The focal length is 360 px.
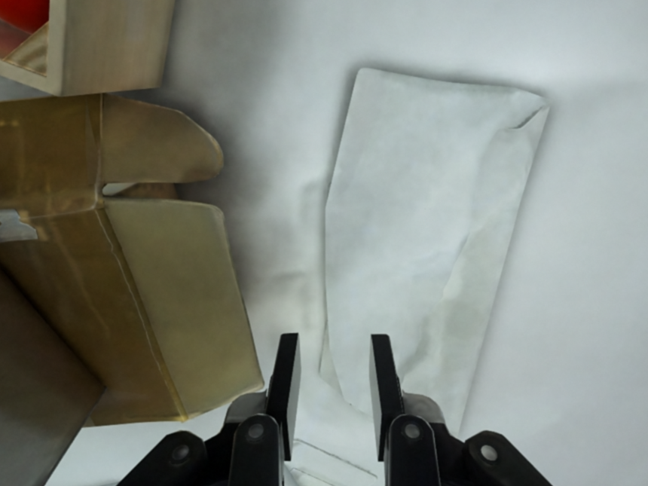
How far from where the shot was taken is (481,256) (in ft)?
0.596

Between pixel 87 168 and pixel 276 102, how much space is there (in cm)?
7.8

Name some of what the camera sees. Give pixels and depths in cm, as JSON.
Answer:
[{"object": "brown cardboard box", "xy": [136, 243], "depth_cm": 13.6}, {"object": "crumpled sheet", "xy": [388, 234], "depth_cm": 17.8}]

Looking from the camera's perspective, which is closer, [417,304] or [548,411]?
[417,304]

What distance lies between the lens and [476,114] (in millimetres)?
150

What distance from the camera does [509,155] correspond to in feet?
0.517

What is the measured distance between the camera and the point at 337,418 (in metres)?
0.246

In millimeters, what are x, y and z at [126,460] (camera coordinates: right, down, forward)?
(-143, 158, 273)

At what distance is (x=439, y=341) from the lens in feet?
0.678

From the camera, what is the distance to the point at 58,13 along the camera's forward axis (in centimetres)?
9.3

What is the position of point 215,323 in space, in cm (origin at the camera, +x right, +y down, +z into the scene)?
(-4.5, 3.3, 15.3)

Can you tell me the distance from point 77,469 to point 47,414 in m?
0.194

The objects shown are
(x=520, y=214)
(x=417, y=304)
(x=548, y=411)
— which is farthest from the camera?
(x=548, y=411)

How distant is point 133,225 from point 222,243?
0.033 metres

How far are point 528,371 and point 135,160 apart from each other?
9.52 inches

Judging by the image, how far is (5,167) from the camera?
0.432 feet

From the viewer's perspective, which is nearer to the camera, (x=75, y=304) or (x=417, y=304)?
(x=75, y=304)

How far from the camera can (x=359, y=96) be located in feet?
0.487
